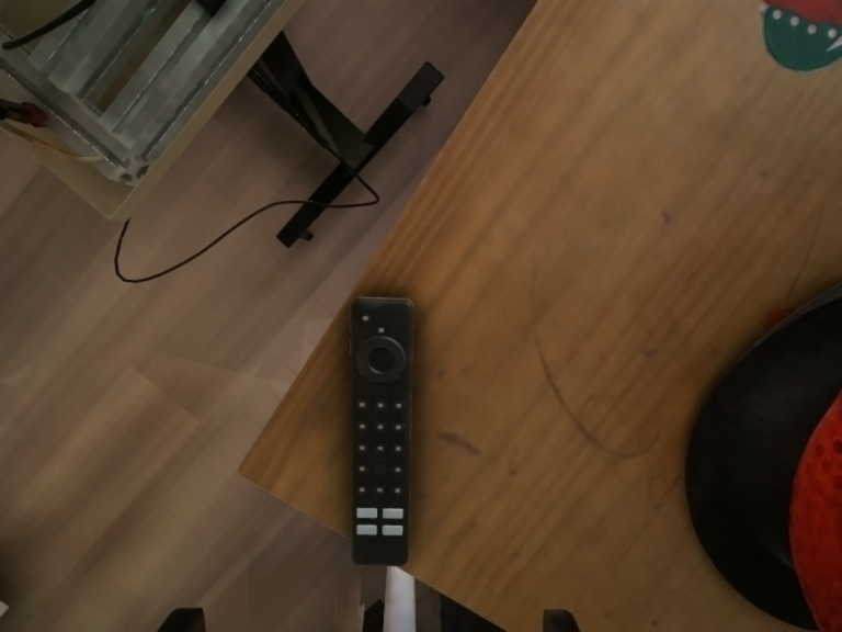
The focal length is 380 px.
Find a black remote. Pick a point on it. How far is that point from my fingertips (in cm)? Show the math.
Where the fingertips would meet: pixel (380, 593), depth: about 10.9 cm
Black remote: pixel (377, 416), depth: about 19.8 cm
Forward = object depth - fingertip depth = 19.8 - 10.9 = 8.9 cm
Right of the fingertips: about -1.1 cm
Down from the fingertips: about -2.8 cm
Total distance = sqrt(forward^2 + right^2 + down^2) = sqrt(8.9^2 + (-1.1)^2 + (-2.8)^2) = 9.4 cm
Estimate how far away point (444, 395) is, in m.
0.21
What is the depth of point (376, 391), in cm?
19.6
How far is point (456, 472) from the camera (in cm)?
22.0
